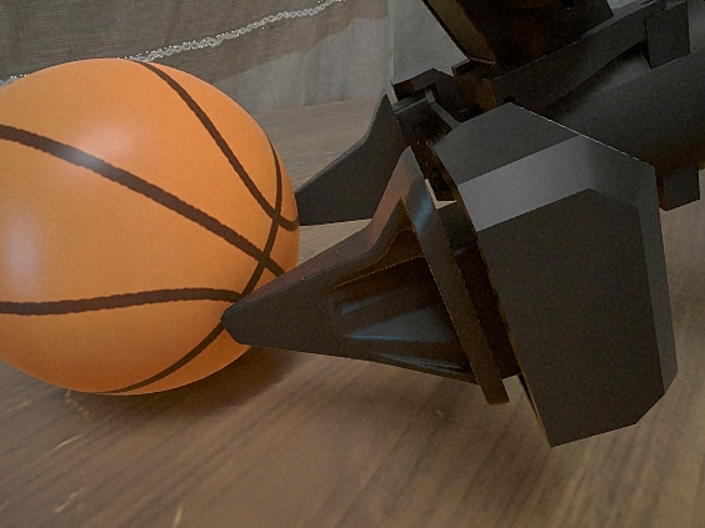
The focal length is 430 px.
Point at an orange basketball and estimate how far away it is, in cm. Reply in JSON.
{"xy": [88, 242], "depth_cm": 10.4}
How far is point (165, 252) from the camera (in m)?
0.11
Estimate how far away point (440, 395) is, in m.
0.17
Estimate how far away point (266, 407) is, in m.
0.16
